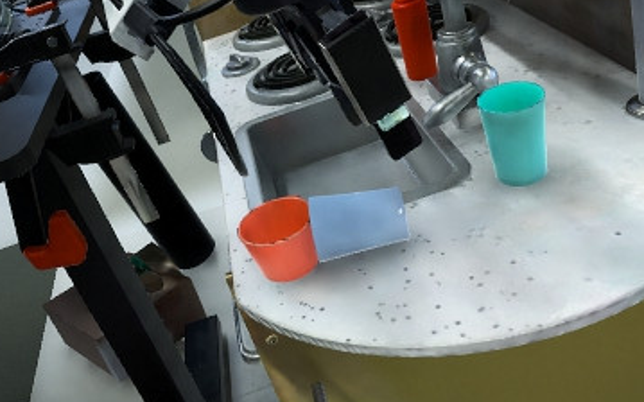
Q1. Compute the depth of the spot at 140,361 in camera coordinates. Answer in m.
A1. 0.902

Q2. Please tell me the depth of the spot at 167,155 as seen from the camera. Answer in m.
A2. 2.088

Q3. The red squeeze bottle at 420,56 is how far from the camera (m)?
A3. 0.699

Q4. What distance is the spot at 440,388 from the camera at (m)?
A4. 0.634

Q5. Roughly how far is the red cup at 277,248 from the red squeeze bottle at 420,56 in the actual scene (m)?
A5. 0.320

Q6. How far is the teal cup at 508,131 from me, looking through this camera (m)?
A6. 0.488

Q7. When you look at this picture and think about how far things are from the camera, which would you say is nearer, the tap lever at 481,74 or the red cup at 277,248?
A7. red cup

